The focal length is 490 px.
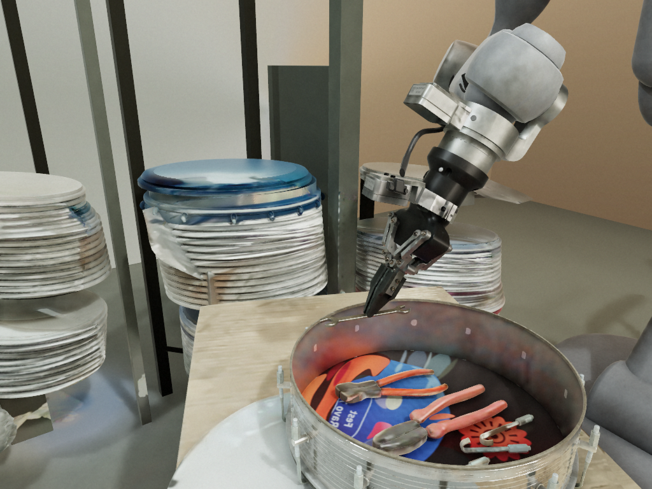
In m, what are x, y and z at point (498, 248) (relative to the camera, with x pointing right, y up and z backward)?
(0.393, -0.008, -1.109)

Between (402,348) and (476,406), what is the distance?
0.474 ft

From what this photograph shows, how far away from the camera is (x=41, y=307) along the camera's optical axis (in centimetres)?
111.4

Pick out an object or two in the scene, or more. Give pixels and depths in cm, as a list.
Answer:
- blue drum (188,205): 90.2 cm

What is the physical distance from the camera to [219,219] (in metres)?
0.89

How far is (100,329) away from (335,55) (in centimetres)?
79.7

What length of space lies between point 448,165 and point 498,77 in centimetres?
9.8

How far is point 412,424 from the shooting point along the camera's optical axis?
543mm

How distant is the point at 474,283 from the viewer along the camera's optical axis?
41.58 inches

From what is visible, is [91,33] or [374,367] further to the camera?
[91,33]

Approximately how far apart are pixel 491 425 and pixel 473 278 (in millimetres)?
521

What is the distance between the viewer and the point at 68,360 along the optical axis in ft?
3.40

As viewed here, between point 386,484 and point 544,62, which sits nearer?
point 386,484

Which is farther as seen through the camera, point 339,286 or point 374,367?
point 339,286

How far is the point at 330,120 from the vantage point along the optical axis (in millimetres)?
974

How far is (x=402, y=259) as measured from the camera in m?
0.52

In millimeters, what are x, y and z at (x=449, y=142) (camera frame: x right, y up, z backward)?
(131, 107, -514)

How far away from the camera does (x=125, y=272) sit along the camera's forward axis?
1.10 metres
